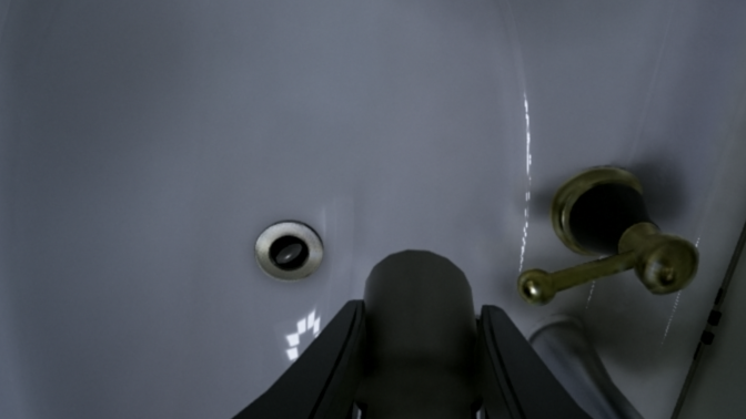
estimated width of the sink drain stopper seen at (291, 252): 6.3 cm
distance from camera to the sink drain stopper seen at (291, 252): 45.3 cm
